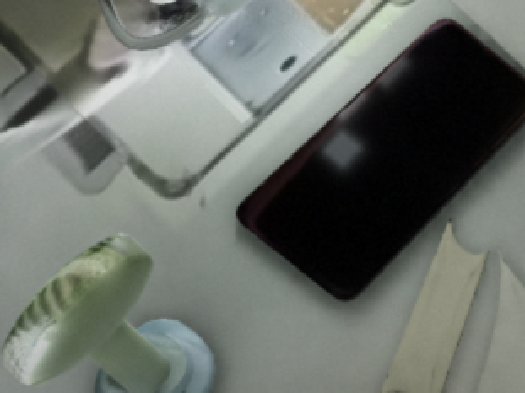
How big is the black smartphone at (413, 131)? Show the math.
True size ≈ 15.3 cm
Edges: (288, 261), (492, 50)
Size in the image = sqrt((492 - 288)^2 + (261 - 50)^2) = 293 px
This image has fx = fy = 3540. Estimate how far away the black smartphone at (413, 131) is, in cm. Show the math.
Depth = focal length * true size / size in the image = 3540 * 15.3 / 293 = 184.9 cm
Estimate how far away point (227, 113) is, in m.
1.870
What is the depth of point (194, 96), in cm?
187.5
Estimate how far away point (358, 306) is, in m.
1.826
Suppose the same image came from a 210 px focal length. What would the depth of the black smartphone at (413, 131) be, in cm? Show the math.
Depth = focal length * true size / size in the image = 210 * 15.3 / 293 = 11.0 cm
